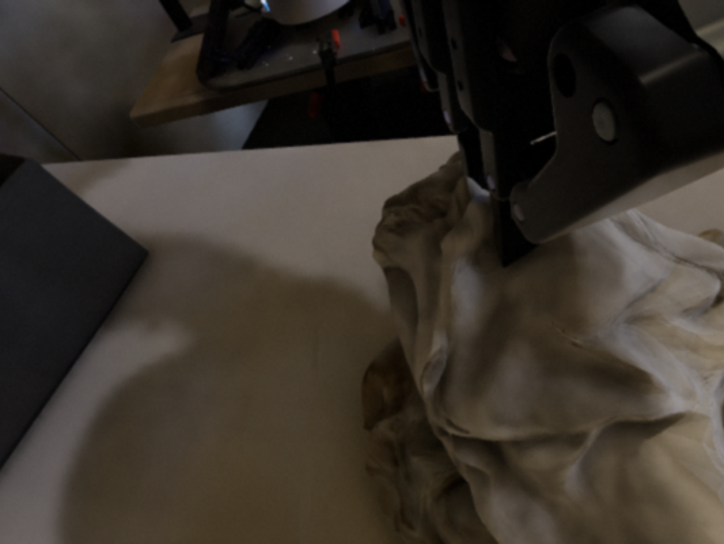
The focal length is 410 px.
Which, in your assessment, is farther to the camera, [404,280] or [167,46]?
[167,46]

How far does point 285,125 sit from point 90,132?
85.5 centimetres

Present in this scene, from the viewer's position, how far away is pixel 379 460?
190mm

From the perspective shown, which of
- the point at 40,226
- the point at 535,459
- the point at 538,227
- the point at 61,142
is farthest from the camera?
the point at 61,142

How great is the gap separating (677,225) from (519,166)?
216 mm

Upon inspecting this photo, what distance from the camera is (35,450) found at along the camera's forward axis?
31.2 cm

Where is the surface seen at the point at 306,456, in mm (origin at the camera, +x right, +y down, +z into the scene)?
(-34, 111, 247)

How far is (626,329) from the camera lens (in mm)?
140

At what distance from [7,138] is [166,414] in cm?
120.1

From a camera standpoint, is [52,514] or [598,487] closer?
[598,487]

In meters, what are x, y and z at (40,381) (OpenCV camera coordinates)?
(-0.264, 0.089, 0.326)

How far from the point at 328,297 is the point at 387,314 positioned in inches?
1.97

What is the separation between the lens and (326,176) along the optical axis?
382 millimetres

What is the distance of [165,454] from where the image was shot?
0.276 metres

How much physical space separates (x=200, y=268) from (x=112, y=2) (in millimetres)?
1431

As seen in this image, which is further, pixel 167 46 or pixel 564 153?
pixel 167 46

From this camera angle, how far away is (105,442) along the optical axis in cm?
29.6

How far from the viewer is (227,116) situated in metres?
1.808

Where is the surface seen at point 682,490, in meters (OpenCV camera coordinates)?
(0.092, 0.062, 0.122)

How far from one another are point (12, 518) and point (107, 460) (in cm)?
8.0

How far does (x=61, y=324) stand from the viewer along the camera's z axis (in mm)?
333

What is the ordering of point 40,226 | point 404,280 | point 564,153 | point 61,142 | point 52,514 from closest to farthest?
point 564,153, point 404,280, point 52,514, point 40,226, point 61,142

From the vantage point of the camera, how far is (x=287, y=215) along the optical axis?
370mm
